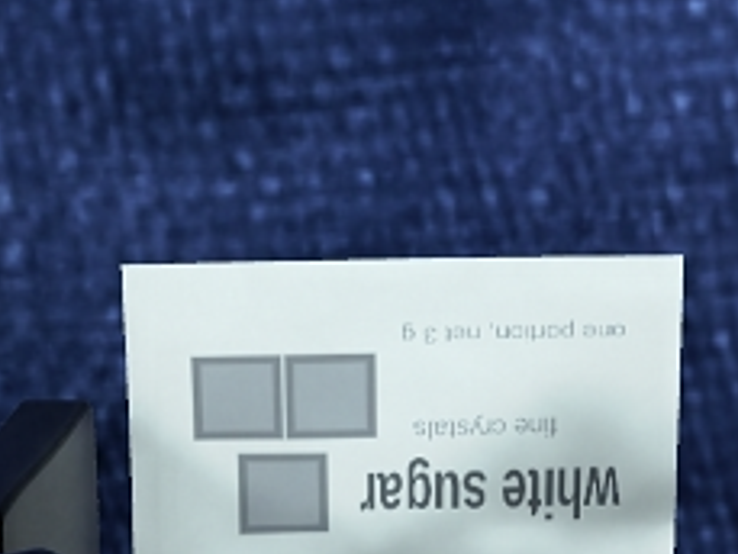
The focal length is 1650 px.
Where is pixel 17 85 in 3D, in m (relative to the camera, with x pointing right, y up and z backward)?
(-0.035, 0.019, -0.168)

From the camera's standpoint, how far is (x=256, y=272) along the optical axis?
0.553 feet

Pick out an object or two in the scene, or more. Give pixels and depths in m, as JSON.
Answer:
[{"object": "small white packet", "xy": [269, 491], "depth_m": 0.172}]

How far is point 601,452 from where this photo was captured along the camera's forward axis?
170mm

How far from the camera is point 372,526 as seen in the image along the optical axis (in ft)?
0.565

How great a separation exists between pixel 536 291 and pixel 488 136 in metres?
0.017

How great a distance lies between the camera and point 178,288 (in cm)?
16.9

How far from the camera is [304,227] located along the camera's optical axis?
0.562 ft

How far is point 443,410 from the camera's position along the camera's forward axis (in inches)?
6.64

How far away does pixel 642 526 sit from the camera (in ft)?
0.563

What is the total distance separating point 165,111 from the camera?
169 millimetres

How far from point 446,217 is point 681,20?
0.031 meters

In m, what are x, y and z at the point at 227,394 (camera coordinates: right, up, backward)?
(-0.015, -0.012, -0.171)
